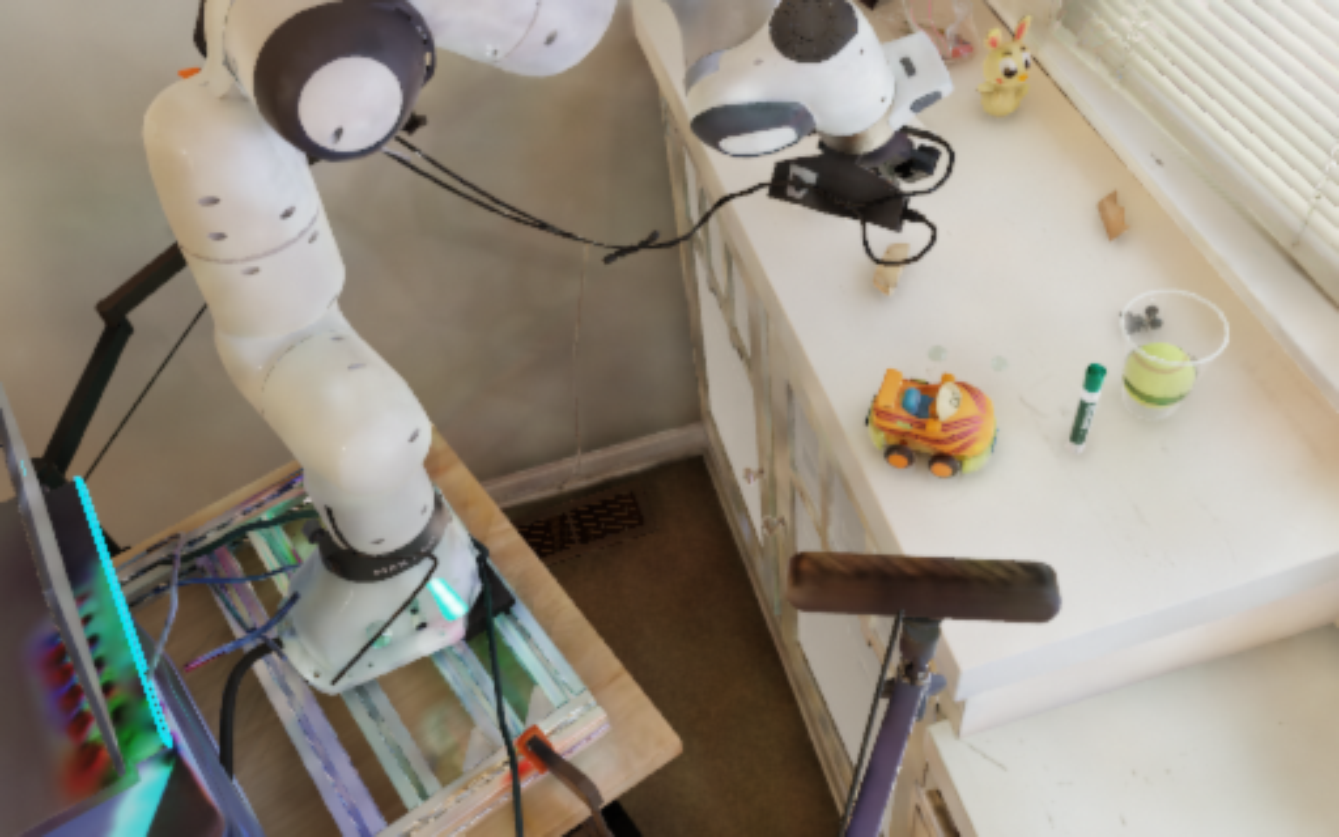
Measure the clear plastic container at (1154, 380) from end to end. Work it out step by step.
Real size ≈ 11.8 cm
Opposite edges: (1174, 290), (1174, 412)
Apparent size = 412 - 290 = 122 px
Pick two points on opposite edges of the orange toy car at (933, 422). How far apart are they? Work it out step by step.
Real size ≈ 12.3 cm
Opposite edges: (868, 408), (995, 436)
Apparent size = sqrt((995 - 868)^2 + (436 - 408)^2) = 130 px
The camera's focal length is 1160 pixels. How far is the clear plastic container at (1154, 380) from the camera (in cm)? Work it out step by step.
Depth = focal length * real size / apparent size = 1160 * 11.8 / 122 = 112.2 cm
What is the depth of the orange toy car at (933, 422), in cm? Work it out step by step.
Depth = focal length * real size / apparent size = 1160 * 12.3 / 130 = 109.8 cm
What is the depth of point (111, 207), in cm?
174.9
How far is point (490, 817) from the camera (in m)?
1.171
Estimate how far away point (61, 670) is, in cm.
104.3
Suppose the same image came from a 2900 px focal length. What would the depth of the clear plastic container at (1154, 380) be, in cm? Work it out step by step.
Depth = focal length * real size / apparent size = 2900 * 11.8 / 122 = 280.5 cm
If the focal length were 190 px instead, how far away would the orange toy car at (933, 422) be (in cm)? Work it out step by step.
Depth = focal length * real size / apparent size = 190 * 12.3 / 130 = 18.0 cm
